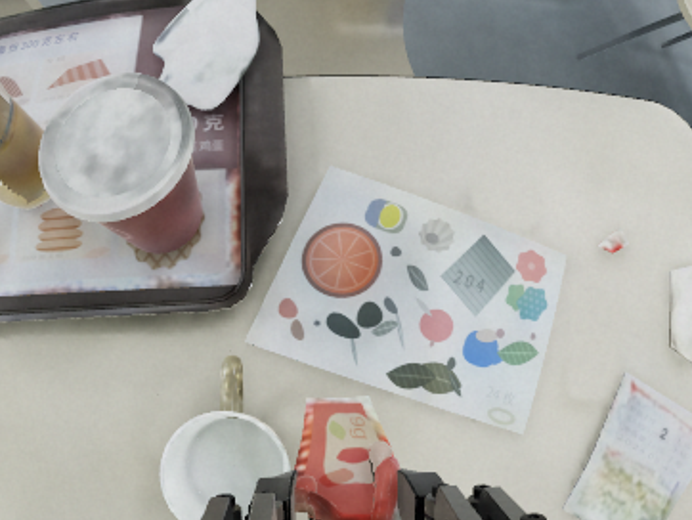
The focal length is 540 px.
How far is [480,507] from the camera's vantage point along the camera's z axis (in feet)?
0.470

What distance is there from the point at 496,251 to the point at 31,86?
41.9cm

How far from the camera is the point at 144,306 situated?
0.350 m

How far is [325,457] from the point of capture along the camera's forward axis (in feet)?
0.730

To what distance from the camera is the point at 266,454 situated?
1.135 feet

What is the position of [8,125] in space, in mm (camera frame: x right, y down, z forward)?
(-210, -90, 284)

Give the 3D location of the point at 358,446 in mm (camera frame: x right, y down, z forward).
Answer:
(6, 82, 227)

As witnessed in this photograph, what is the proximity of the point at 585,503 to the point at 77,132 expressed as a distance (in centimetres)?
43.4

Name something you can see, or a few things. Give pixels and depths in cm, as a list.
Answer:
- colourful sticker sheet (410, 293): 38.9 cm
- flat rectangular packet (654, 440): 37.6 cm
- dark serving tray (270, 209): 37.6 cm

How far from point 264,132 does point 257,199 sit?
0.054 m

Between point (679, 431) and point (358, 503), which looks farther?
point (679, 431)

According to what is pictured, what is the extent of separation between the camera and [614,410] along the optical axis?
1.239ft

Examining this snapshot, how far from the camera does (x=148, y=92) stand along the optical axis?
27.5 centimetres

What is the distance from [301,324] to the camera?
14.78 inches

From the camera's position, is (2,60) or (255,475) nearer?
(255,475)

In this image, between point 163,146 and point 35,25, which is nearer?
point 163,146

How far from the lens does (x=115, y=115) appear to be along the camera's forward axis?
10.59 inches

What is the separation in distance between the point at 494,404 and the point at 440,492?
24.8cm
